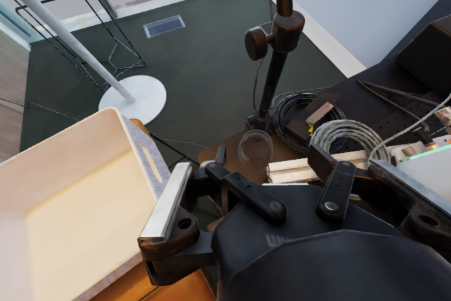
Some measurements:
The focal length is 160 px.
planar end effector move to the clear tumbler (mm) ... 5 to the left, 52 down
the grey cable coil at (323, 132) L/R of the jaws ... right
the black coil at (305, 98) lateral position vs fingertips (mm) ... 140 to the right
lateral move to align with pixel (407, 136) (mm) ... 351 to the right
pixel (102, 148) side relative to gripper (left/right) ... left
the black coil at (305, 98) vertical alignment error from the gripper axis, hand camera (mm) ... 19 up
the clear tumbler distance from lens (mm) ... 286
